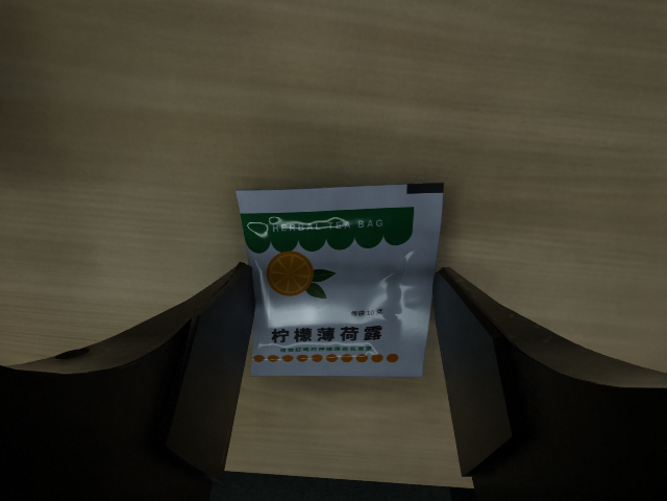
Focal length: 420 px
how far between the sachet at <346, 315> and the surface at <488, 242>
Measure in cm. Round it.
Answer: It comes to 6 cm.
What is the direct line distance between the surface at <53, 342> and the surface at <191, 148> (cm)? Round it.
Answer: About 12 cm, straight-line.
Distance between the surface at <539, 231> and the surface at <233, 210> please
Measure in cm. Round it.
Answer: My estimate is 12 cm.
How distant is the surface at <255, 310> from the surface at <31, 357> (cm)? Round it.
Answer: Roughly 12 cm in a straight line.
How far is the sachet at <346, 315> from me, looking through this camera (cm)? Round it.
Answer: The sachet at <346, 315> sits about 15 cm away.
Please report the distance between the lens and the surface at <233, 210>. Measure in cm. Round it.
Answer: The depth is 16 cm.
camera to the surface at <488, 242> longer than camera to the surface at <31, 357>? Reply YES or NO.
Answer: NO
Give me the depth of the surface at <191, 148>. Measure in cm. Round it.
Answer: Somewhere near 15 cm.
